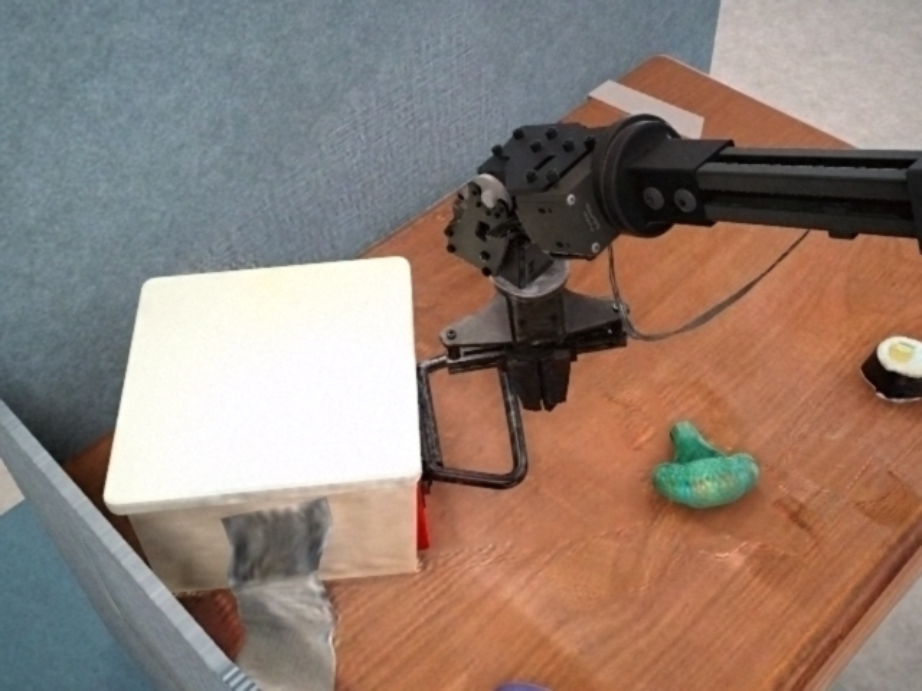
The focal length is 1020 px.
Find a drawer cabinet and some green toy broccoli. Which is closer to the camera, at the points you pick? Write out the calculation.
Drawer cabinet: pixel (235, 423), depth ≈ 50.4 cm
Green toy broccoli: pixel (706, 474), depth ≈ 55.9 cm
Depths: 50.4 < 55.9
Answer: drawer cabinet
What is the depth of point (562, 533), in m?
0.570
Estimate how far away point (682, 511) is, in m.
0.575
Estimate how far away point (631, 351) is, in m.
0.652
